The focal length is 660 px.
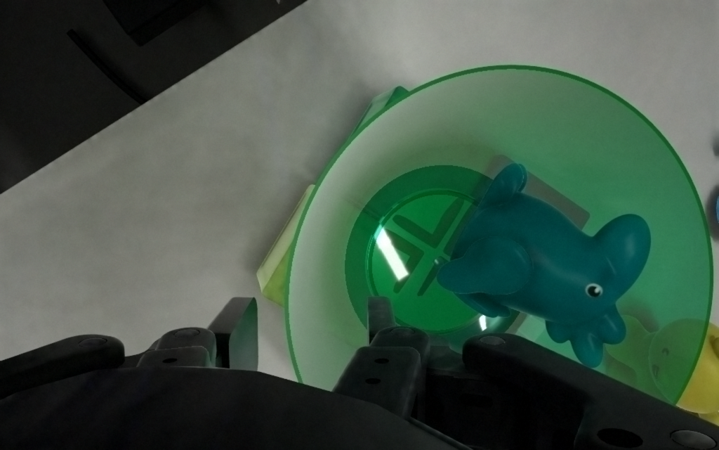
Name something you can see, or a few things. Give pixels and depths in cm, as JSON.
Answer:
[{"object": "dark teal toy", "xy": [534, 266], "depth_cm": 24.7}]

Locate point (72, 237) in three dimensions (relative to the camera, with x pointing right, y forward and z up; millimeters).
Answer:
(-140, 320, -6)

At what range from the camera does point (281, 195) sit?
0.337m

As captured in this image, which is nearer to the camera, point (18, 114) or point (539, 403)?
point (539, 403)

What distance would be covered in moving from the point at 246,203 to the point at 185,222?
32mm

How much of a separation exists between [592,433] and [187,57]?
35.12 inches

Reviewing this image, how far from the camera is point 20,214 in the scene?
0.314 meters

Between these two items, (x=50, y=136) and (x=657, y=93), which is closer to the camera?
(x=657, y=93)

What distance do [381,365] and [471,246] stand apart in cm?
15.2

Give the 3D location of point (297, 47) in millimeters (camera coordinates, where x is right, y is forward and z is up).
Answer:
(-31, 330, 89)

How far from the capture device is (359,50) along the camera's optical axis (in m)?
0.336

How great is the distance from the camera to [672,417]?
0.097 meters

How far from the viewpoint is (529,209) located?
25.5cm

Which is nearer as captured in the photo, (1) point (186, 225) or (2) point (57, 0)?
(1) point (186, 225)

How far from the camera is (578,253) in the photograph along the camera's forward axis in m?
0.249

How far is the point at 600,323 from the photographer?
0.255m

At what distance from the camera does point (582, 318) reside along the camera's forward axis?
0.830 feet

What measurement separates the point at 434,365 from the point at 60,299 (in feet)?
0.813
